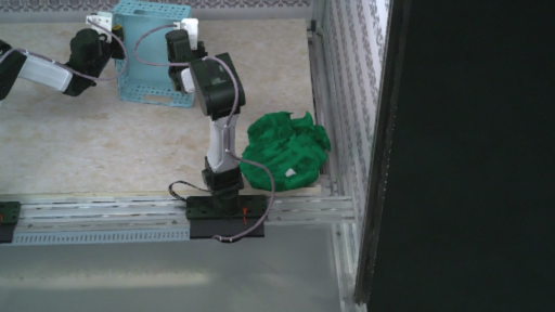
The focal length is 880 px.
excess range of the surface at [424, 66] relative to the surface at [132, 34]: 1.36 m
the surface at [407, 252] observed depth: 3.08 m
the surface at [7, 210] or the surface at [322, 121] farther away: the surface at [322, 121]
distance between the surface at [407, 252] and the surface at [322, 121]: 0.80 m
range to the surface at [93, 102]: 2.46 m
